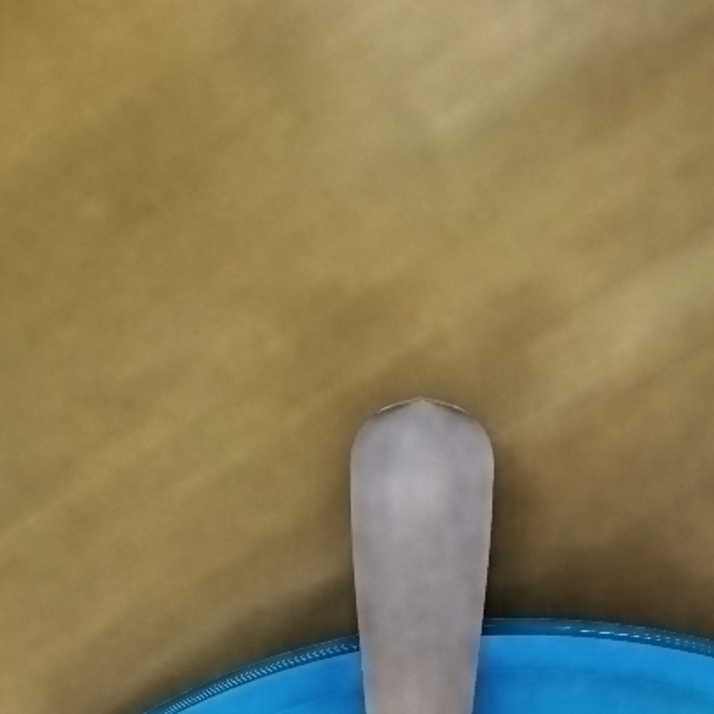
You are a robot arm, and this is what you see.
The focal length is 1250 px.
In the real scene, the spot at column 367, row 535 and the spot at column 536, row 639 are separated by 27 mm, point to point.
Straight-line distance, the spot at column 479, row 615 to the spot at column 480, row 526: 11 mm.
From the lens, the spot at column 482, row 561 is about 139 mm away.
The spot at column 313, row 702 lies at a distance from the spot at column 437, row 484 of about 41 mm.
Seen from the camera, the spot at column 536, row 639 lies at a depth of 149 mm.
